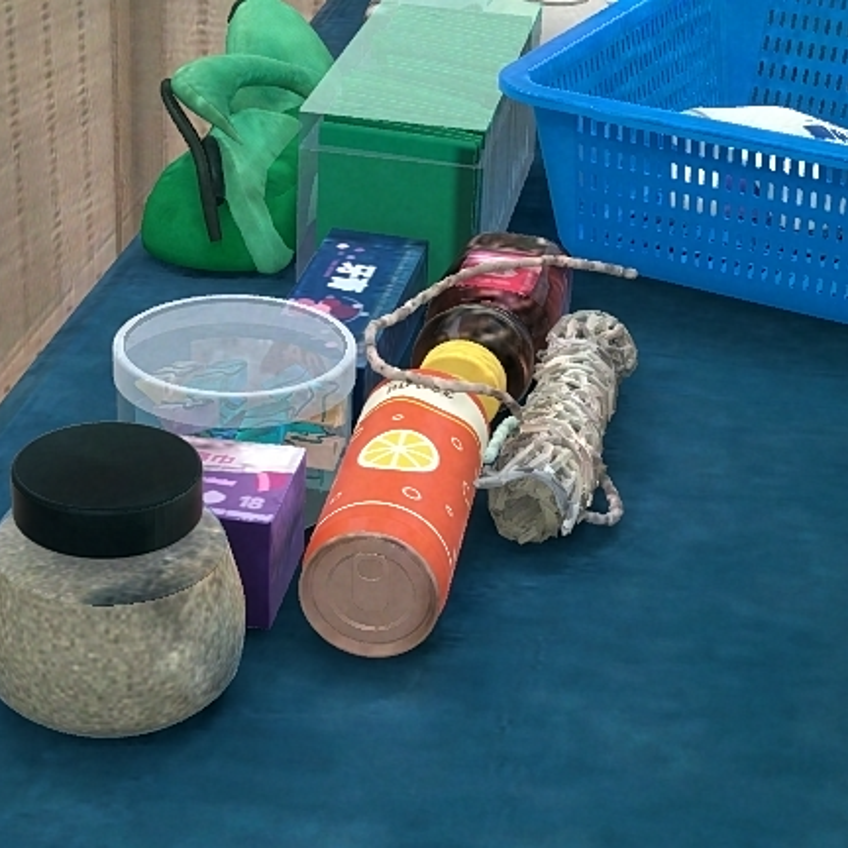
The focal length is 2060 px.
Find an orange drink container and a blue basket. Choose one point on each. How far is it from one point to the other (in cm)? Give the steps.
Orange drink container: pixel (401, 438), depth ≈ 81.6 cm
Blue basket: pixel (619, 146), depth ≈ 106.5 cm
Difference in the image plane ≈ 18.9 cm
Depth difference = 106.5 - 81.6 = 24.9 cm
Straight-line distance = √(difference in the image plane² + depth difference²) = √(18.9² + 24.9²) = 31.3 cm
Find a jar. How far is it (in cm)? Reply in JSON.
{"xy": [140, 646], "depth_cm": 69.7}
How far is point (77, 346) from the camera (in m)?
1.012
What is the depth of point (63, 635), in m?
0.695
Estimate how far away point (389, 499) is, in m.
0.772
